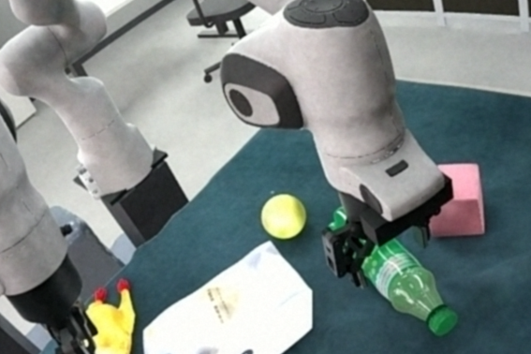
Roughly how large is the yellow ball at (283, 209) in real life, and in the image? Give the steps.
Real size ≈ 6.4 cm
Edge pixels: (283, 194), (283, 237)
Size in the image = 237 − 194 = 43 px
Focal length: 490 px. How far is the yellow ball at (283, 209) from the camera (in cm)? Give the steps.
Depth = focal length × real size ÷ size in the image = 490 × 6.4 ÷ 43 = 72.9 cm
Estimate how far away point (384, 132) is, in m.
0.417
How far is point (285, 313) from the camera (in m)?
0.525
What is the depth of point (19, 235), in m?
0.349
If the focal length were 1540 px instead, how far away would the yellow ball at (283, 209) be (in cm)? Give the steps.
Depth = focal length × real size ÷ size in the image = 1540 × 6.4 ÷ 43 = 229.2 cm
